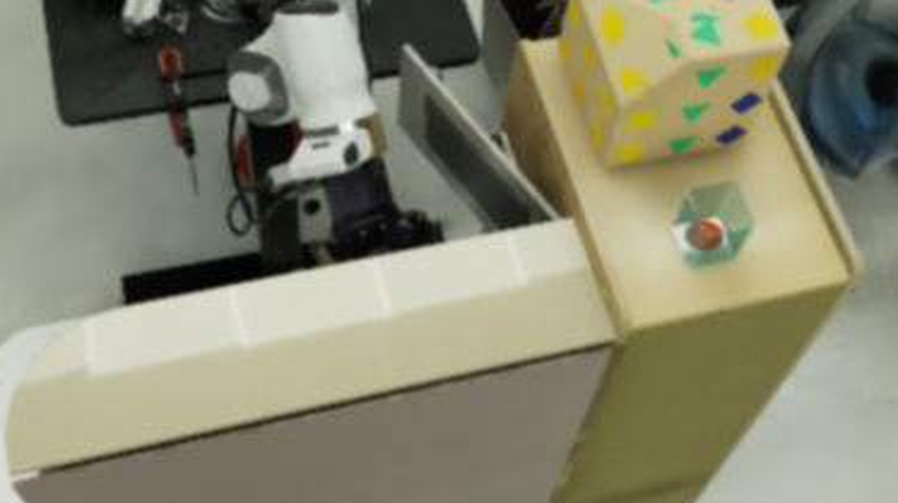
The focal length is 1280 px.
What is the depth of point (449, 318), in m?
1.345
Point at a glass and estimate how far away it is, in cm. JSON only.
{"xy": [696, 200], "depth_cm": 136.5}
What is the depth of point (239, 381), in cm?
128.6
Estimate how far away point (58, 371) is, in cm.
126.9
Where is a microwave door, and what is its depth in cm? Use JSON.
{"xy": [461, 135], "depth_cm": 151.5}
